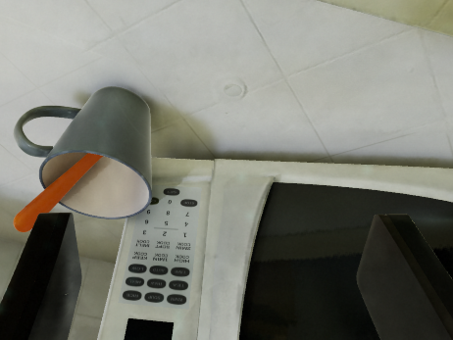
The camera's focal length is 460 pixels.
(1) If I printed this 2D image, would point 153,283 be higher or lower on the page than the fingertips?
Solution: lower
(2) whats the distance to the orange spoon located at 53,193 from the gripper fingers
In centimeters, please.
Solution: 31.9 cm
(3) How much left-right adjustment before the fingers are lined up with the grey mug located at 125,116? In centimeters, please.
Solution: left: 5.3 cm
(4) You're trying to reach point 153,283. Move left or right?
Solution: left
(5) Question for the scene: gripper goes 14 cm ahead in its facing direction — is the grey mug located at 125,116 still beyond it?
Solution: yes
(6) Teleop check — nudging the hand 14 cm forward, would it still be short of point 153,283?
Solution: yes
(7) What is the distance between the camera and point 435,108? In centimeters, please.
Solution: 41.2 cm
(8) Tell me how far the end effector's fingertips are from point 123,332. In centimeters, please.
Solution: 28.1 cm
